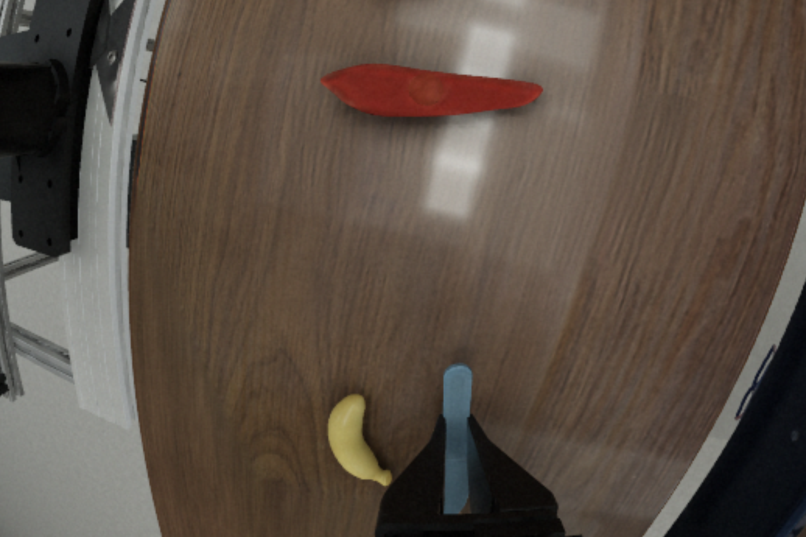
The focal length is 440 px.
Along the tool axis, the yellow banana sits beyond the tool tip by 2 cm.
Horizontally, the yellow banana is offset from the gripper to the left.
